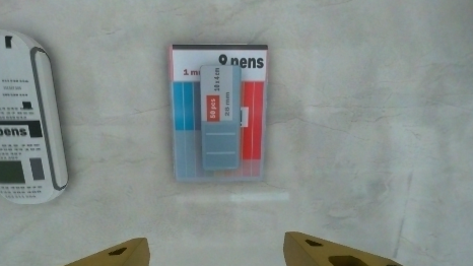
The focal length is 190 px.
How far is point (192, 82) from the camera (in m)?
0.187
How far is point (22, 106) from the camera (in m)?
0.173
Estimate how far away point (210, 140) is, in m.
0.185
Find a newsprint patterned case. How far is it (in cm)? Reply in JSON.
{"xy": [20, 73], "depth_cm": 16.8}
